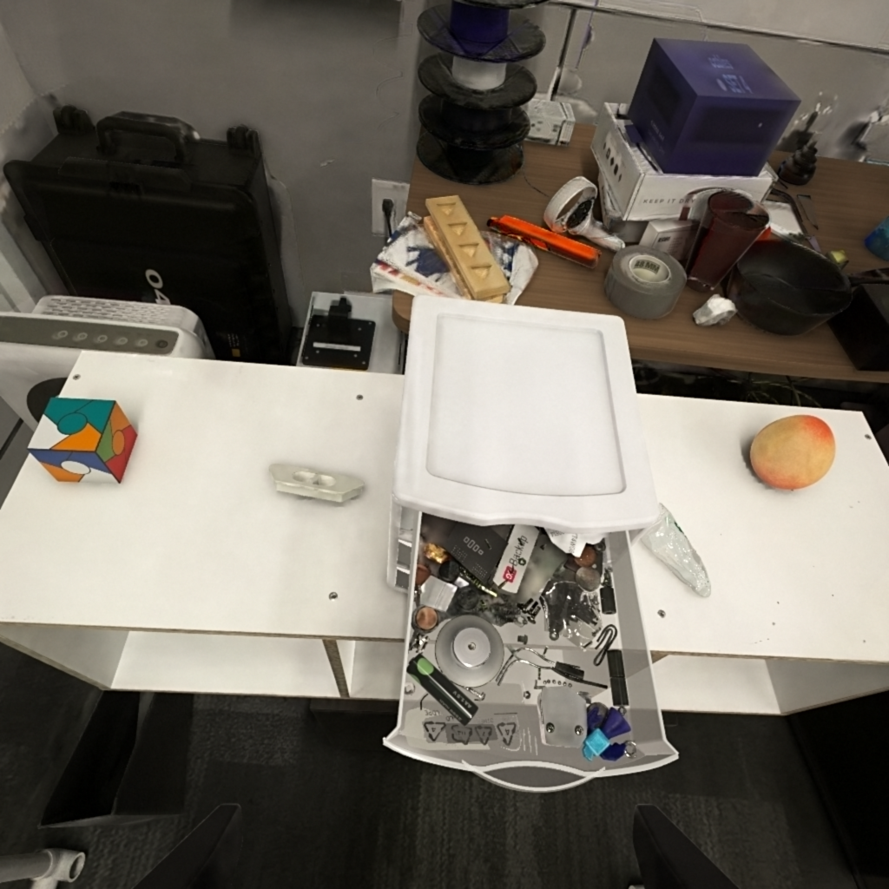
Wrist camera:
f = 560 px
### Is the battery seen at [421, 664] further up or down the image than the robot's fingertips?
The battery seen at [421, 664] is further up in the image.

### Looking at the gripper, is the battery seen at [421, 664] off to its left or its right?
Going by the photo, left.

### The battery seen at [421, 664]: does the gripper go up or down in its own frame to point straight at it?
In the gripper frame, pointing straight at the battery seen at [421, 664] requires the gripper to move down.

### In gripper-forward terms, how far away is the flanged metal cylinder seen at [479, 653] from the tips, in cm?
Approximately 22 centimetres.

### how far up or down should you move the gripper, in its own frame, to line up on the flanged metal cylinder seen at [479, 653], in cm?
For the arm to point straight at the flanged metal cylinder seen at [479, 653], its up/down shift in the end effector's frame is 9 centimetres down.

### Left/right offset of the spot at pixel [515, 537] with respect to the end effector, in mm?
About 52 millimetres to the right, I think.

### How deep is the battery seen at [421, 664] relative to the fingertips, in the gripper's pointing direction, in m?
Approx. 0.21 metres.

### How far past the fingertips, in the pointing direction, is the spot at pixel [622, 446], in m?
0.29 metres or so.

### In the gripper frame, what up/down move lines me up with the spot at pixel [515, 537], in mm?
For the arm to point straight at the spot at pixel [515, 537], its up/down shift in the tool frame is 36 millimetres down.

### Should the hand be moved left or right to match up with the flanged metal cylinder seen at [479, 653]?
It's right for the flanged metal cylinder seen at [479, 653].

